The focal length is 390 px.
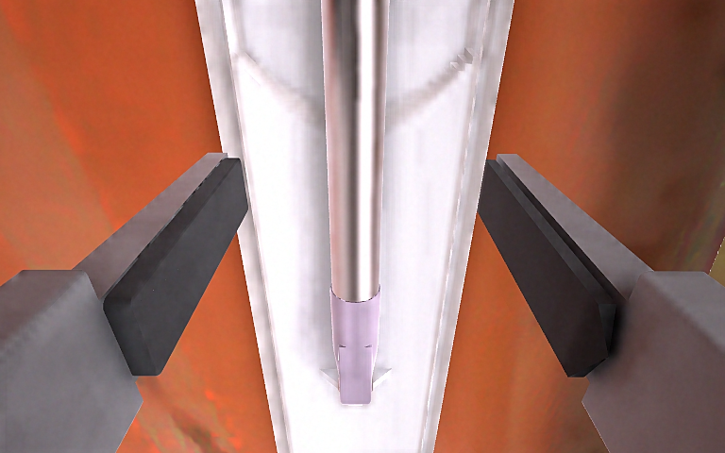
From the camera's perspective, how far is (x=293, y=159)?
162mm

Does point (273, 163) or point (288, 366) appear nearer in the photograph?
point (273, 163)

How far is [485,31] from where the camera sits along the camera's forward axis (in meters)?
0.144

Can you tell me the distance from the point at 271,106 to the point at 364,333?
4.25 inches

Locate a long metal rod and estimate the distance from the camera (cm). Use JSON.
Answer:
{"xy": [357, 125], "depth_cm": 13.3}

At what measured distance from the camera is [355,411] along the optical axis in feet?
0.813

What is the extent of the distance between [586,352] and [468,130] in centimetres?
12.6

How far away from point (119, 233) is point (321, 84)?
0.115 metres

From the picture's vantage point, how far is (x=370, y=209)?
5.93 inches

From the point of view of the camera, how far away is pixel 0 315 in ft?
0.110

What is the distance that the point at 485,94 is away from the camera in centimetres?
15.5

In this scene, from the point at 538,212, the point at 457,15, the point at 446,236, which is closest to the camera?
the point at 538,212

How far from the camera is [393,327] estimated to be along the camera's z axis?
8.33 inches

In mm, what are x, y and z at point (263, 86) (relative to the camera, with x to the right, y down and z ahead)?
(-38, -54, 148)

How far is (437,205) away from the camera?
6.86 inches

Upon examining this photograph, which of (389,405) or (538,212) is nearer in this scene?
(538,212)

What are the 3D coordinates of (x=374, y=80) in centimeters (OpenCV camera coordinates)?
(0.4, -4.8, 12.8)
